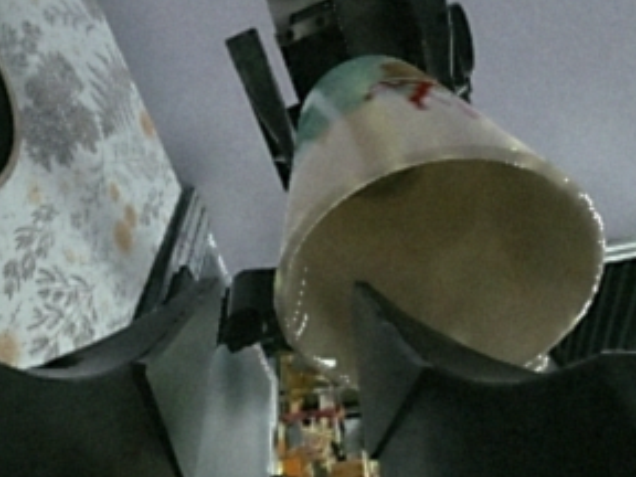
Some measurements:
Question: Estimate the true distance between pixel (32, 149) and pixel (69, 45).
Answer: Roughly 167 mm.

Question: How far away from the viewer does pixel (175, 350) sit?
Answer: Roughly 91 mm.

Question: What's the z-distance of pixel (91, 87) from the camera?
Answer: Roughly 516 mm.

